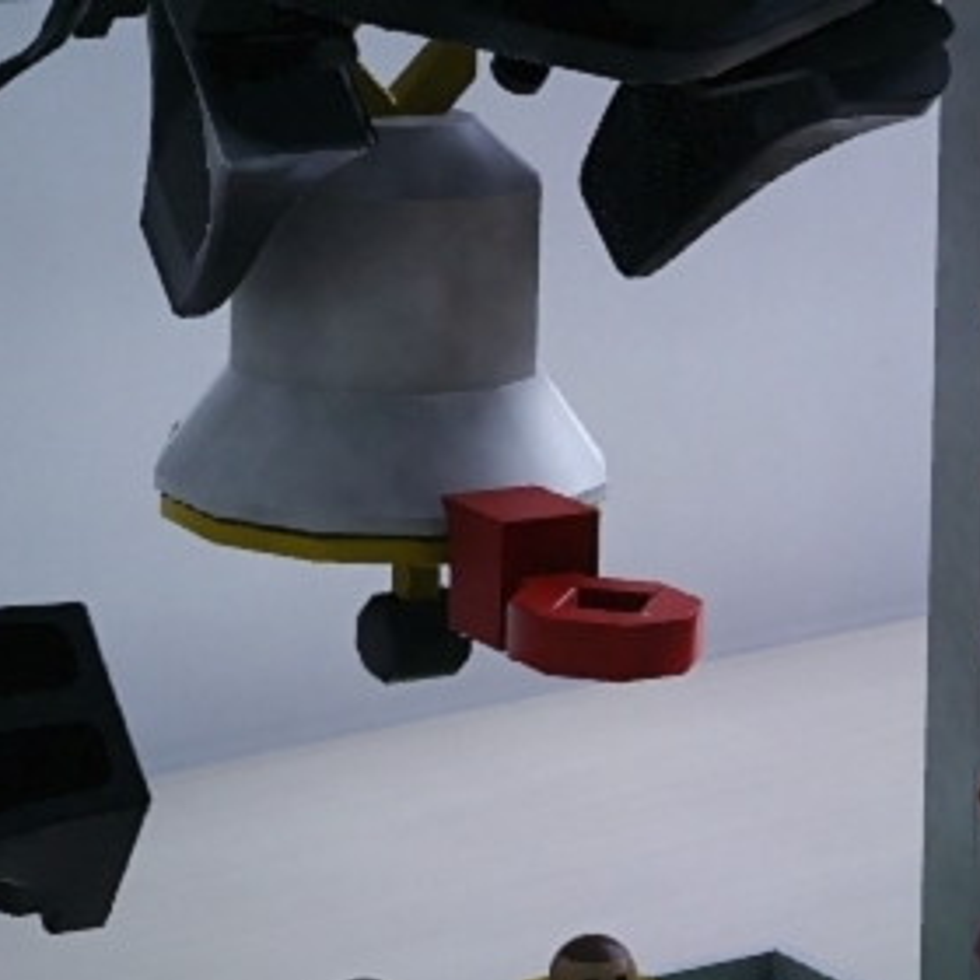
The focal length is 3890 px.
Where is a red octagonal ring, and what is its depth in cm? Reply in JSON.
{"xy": [547, 635], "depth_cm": 57.8}
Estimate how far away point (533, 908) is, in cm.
90.5
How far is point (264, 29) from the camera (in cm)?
55.4
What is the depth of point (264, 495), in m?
0.614
